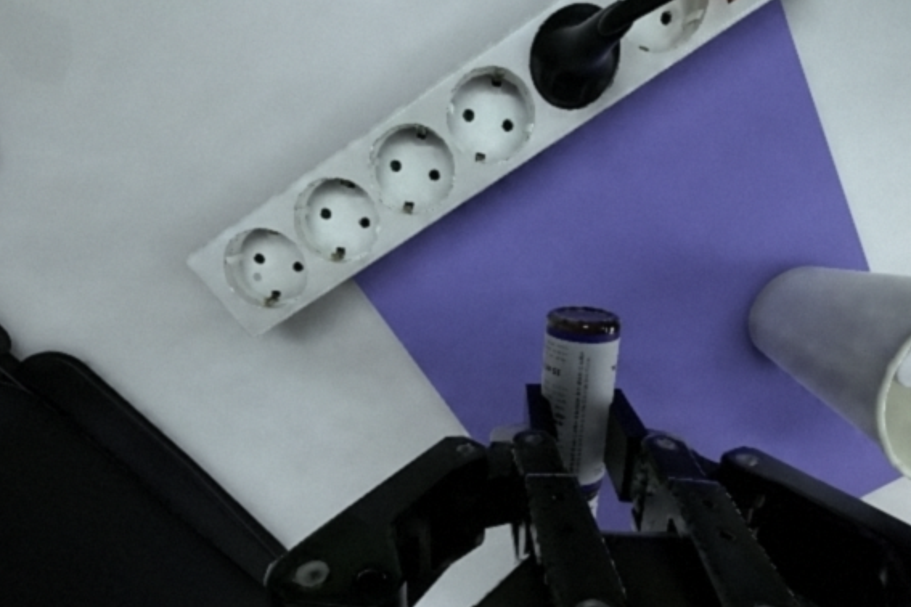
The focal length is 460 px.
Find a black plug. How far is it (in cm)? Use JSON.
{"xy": [558, 73], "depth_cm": 19.0}
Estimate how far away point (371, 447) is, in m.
0.30
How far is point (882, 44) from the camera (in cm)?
23.7
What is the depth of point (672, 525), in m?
0.10
